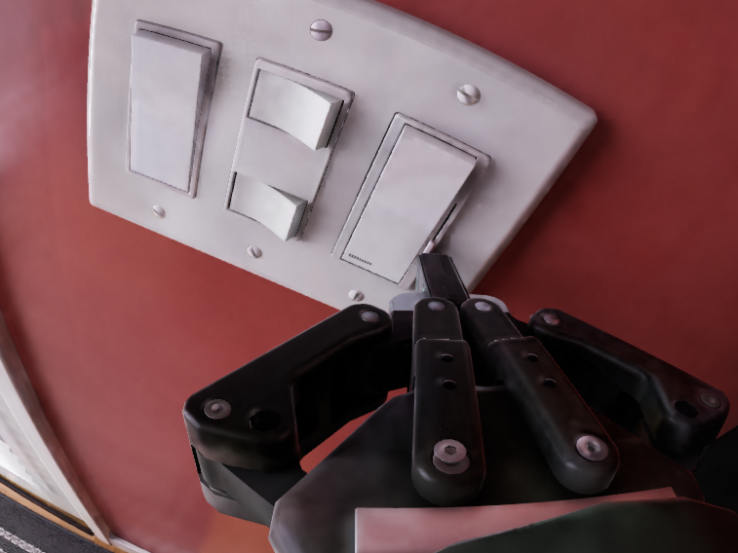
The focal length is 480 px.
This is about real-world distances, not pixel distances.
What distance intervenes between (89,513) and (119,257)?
0.737m

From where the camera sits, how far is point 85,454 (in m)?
0.489

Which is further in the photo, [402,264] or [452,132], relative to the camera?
[402,264]

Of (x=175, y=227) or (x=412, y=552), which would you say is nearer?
(x=412, y=552)

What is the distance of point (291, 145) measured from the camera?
0.511ft

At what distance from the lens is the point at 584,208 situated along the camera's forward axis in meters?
0.156

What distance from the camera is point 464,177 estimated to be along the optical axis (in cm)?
14.6

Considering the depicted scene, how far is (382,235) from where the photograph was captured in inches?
6.74

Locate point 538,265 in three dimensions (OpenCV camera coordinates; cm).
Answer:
(6.4, -0.5, 17.7)

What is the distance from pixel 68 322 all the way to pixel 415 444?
297 millimetres

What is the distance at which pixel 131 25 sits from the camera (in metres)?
0.135

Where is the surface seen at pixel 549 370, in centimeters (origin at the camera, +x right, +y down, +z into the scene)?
(3.7, 1.9, 9.4)

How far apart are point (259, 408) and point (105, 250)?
0.185 m

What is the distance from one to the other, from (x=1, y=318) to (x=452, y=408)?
0.380 m

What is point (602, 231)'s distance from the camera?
160mm

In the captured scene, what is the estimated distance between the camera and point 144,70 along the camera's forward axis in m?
0.141

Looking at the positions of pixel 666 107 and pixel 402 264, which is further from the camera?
pixel 402 264
